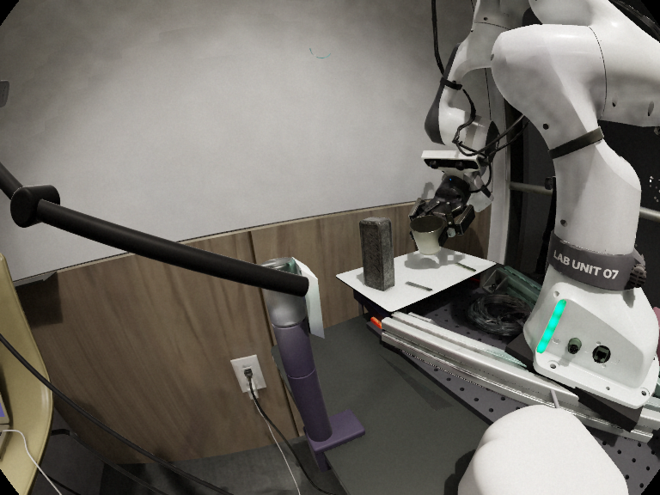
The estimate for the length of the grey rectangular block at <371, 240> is 5.1 inches.
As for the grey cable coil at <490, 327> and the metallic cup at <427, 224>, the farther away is the metallic cup.
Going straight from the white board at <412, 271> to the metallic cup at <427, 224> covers 4.0 inches.
